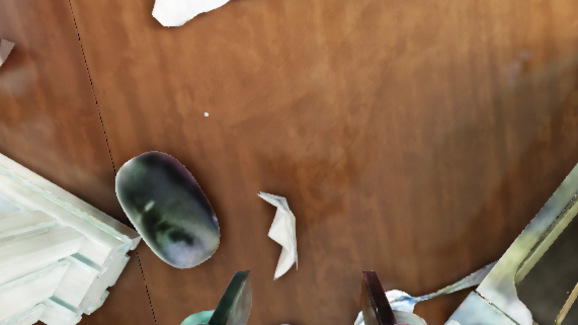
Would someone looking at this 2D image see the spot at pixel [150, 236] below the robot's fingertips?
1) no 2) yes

1)

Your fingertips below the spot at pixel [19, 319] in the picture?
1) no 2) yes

1)

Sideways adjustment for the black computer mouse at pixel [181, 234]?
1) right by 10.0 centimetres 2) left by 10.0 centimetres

2)

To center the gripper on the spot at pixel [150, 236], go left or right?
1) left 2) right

1)

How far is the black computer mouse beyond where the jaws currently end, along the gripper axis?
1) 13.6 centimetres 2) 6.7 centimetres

2)

